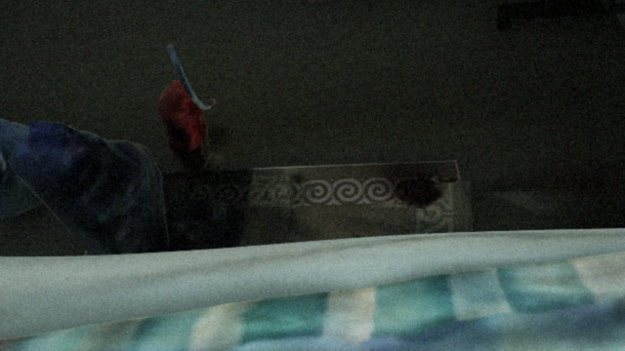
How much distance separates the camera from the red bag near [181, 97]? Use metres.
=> around 1.54m
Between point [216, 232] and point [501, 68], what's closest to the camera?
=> point [216, 232]
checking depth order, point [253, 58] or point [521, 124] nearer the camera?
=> point [521, 124]
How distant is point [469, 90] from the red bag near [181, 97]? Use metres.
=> around 0.99m
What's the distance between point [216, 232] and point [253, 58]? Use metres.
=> around 0.82m
